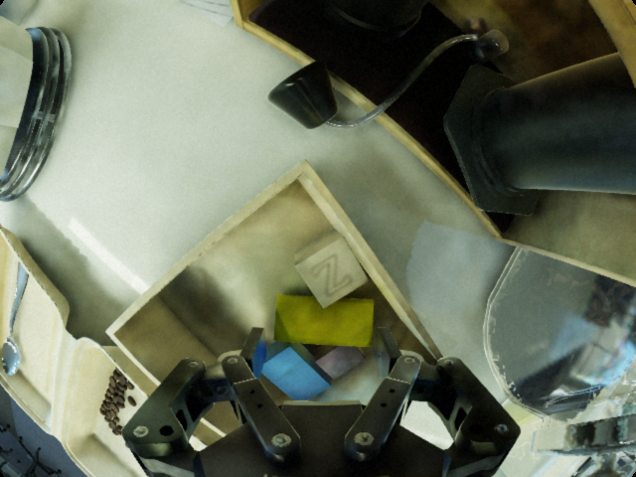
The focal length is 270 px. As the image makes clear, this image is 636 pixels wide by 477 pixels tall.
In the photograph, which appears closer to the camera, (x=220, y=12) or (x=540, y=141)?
(x=540, y=141)

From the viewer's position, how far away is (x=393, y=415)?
0.250 ft

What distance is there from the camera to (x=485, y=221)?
176 mm

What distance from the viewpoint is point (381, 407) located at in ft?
0.265

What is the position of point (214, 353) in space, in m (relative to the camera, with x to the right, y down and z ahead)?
(-0.075, 0.083, 0.174)

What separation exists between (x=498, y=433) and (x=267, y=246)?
0.152m

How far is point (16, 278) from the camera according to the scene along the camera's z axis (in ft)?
0.462

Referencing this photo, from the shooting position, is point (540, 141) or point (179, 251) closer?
point (540, 141)

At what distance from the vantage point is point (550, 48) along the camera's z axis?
0.098 m

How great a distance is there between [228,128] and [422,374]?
175 millimetres

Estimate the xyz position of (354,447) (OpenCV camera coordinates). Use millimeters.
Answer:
(11, 62, 63)

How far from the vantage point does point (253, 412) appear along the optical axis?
0.257 ft

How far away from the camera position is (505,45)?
0.349ft

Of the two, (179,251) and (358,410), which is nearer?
(358,410)

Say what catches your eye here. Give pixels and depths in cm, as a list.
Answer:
- letter cube (338,269): 14.2 cm
- paper towel holder (35,115): 10.5 cm
- silver spoon (20,289): 14.0 cm
- black cylinder (588,116): 5.9 cm
- yellow block (298,314): 15.9 cm

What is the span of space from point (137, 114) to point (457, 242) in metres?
0.247

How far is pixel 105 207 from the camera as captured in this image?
0.151 m

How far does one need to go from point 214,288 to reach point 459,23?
26.1cm
